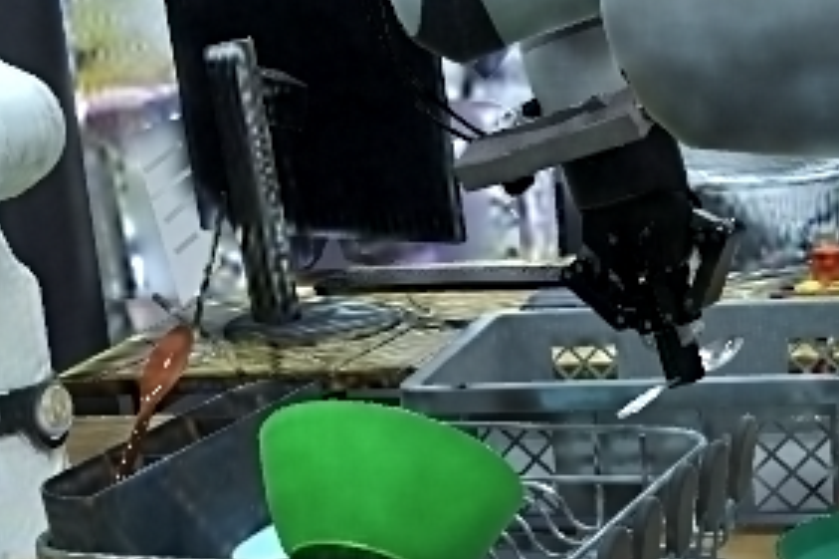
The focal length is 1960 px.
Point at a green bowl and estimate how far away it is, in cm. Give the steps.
Position in the image: (380, 506)
Edge pixels: (262, 479), (525, 494)
Apparent span = √((525 − 262)² + (494 − 479)²) = 263 px
True span ≈ 14.9 cm
Depth = focal length × true span / apparent span = 1960 × 14.9 / 263 = 111.0 cm
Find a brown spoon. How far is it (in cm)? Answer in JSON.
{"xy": [165, 375], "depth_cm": 130.5}
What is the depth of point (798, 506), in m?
1.48
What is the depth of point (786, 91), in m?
0.54
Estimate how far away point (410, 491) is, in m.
1.07
